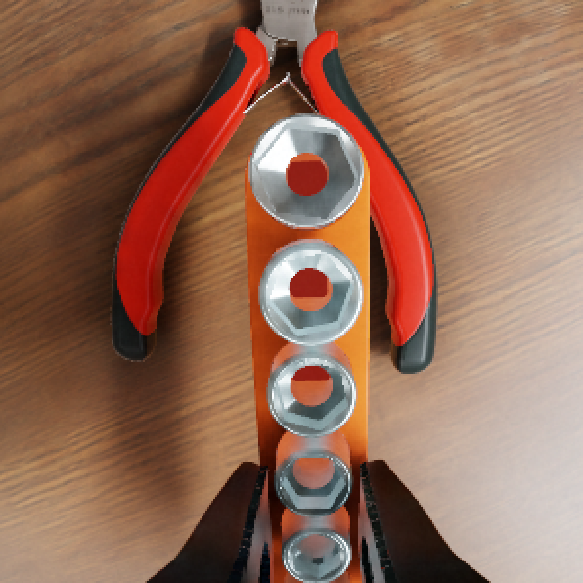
### need width of the steel socket at <335, 321>
a: 1.4cm b: 2.9cm
a

